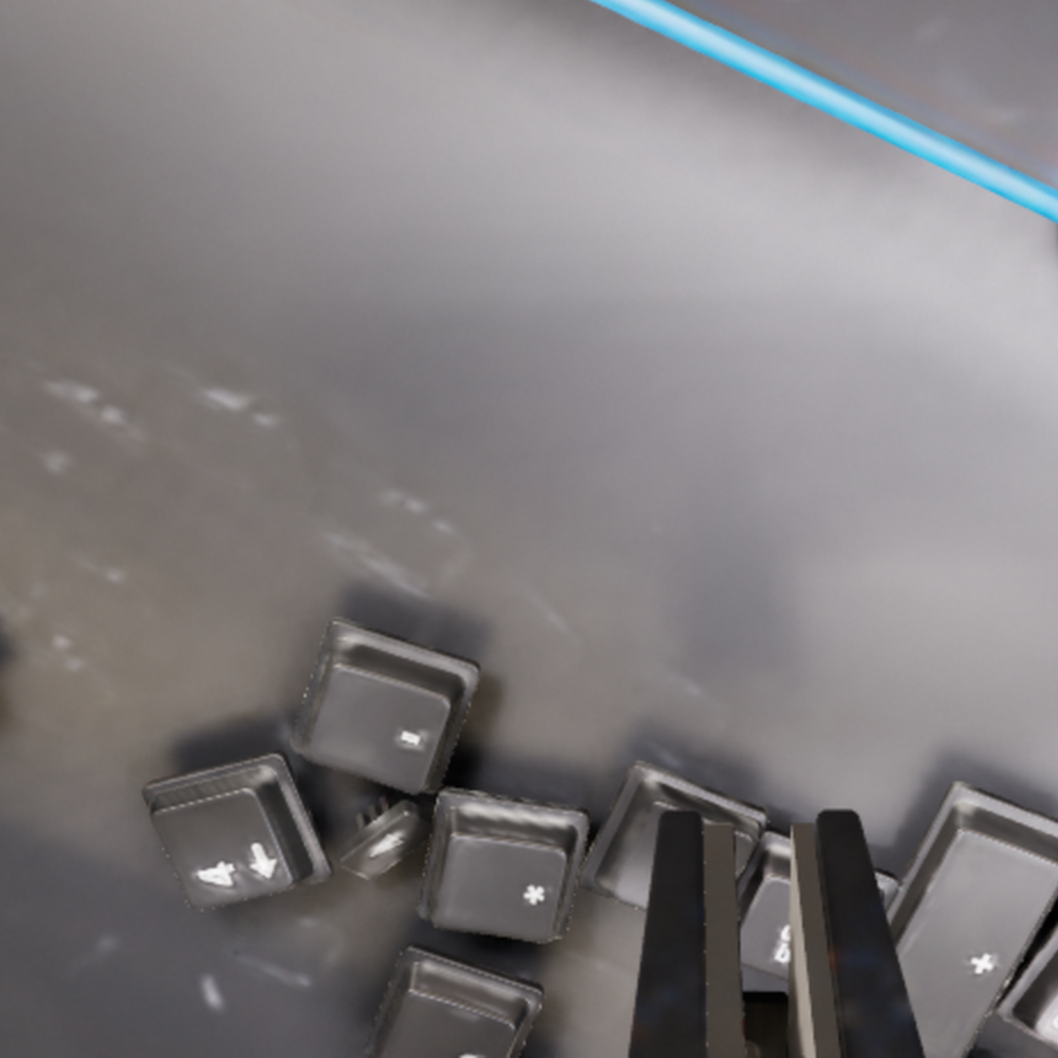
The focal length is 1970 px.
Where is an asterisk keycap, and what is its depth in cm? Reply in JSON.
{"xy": [529, 894], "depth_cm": 23.0}
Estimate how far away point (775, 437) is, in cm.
22.0
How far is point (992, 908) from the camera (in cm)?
23.1
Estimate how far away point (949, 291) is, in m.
0.214
